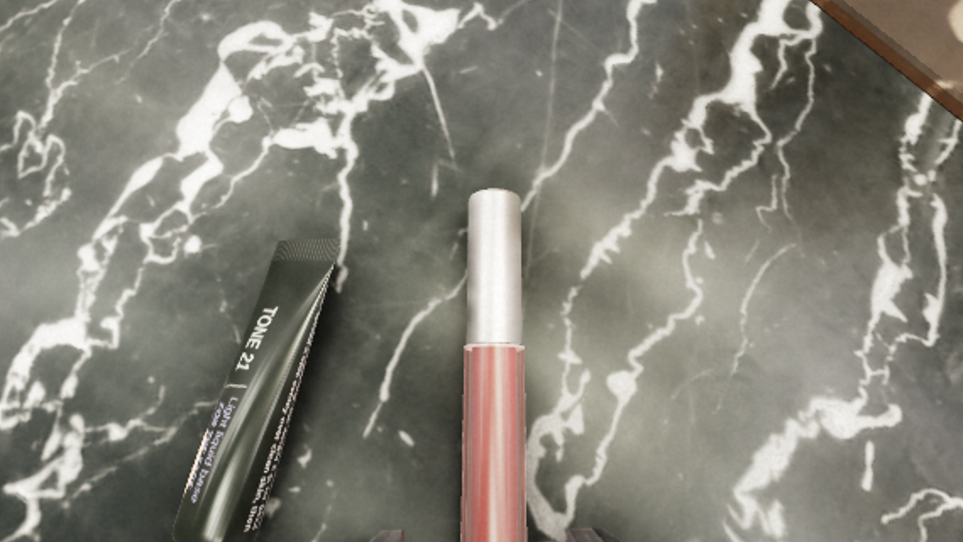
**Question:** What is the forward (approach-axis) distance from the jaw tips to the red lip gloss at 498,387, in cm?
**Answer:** 2.1 cm more.

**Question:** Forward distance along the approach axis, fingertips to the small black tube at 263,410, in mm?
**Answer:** Still 16 mm.

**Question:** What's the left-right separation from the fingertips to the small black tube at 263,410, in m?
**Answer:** My estimate is 0.052 m left.

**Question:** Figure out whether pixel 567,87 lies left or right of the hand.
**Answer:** Pretty sure it's right.

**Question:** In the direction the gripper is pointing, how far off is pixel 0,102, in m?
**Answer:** Roughly 0.091 m ahead of the tips.

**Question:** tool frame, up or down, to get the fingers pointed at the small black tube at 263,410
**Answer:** You'd move up.

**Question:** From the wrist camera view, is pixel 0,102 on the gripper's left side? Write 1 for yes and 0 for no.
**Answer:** 1

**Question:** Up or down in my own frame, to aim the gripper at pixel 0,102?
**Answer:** Go up.

